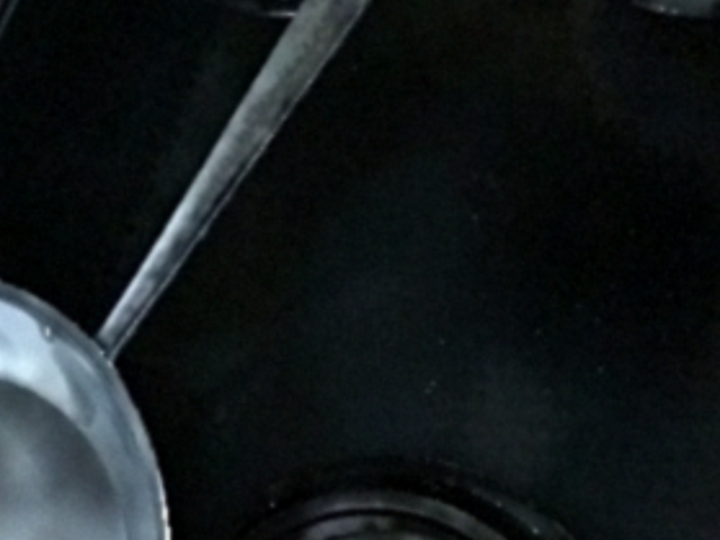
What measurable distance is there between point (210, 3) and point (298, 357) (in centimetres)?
22.1

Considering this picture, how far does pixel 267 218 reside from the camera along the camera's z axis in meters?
0.682

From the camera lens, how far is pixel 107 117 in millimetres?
738

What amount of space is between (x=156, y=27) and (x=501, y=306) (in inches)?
10.60

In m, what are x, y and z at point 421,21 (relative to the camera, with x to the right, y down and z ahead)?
(0.032, -0.130, 0.690)

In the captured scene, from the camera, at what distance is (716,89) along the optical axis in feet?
2.057

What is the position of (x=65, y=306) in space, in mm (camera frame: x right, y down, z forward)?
(-159, 20, 704)

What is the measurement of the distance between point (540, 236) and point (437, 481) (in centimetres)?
12.3

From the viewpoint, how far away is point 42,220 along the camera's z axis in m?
0.729

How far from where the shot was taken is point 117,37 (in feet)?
2.477

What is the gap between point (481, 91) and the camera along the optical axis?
26.21 inches

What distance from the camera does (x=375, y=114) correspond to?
2.234ft

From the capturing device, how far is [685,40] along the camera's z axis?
64.0 centimetres

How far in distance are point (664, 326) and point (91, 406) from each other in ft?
0.893

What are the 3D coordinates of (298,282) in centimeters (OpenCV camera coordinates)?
(-3.2, 0.6, 66.4)

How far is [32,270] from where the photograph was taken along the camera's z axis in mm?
720
